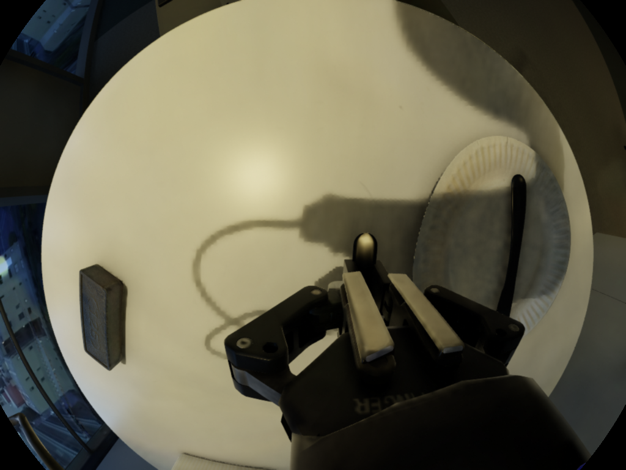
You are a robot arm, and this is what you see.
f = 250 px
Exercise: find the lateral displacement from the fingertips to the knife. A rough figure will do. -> Right 16 cm
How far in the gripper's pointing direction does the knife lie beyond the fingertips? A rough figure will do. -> 3 cm
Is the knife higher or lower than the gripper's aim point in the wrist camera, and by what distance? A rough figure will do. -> Up 4 cm
